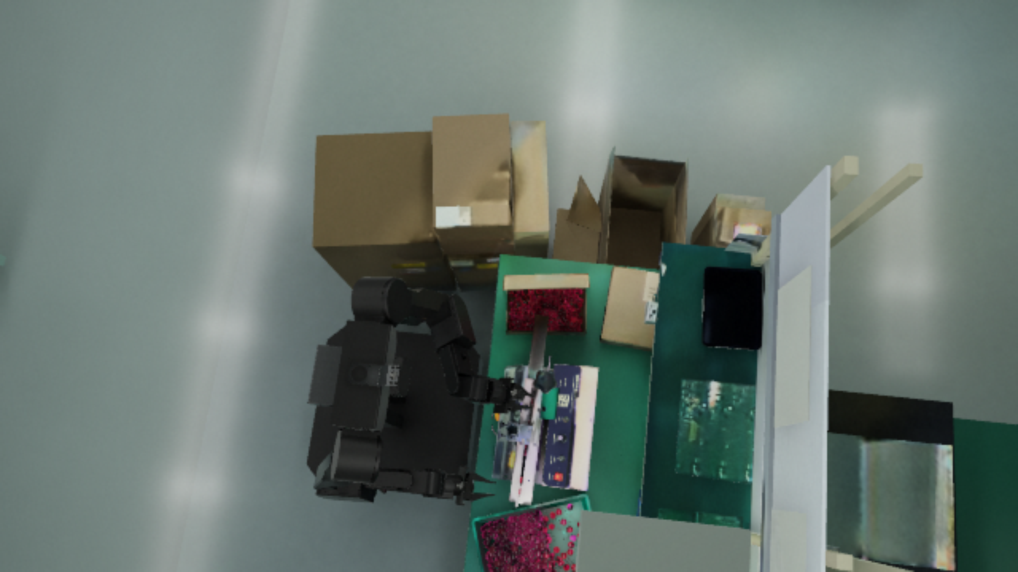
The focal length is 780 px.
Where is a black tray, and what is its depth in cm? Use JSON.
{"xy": [735, 296], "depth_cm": 224.6}
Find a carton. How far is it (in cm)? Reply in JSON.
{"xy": [466, 224], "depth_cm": 258.0}
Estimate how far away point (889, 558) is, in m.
2.087
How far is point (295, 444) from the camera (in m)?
3.241
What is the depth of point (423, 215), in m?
2.729
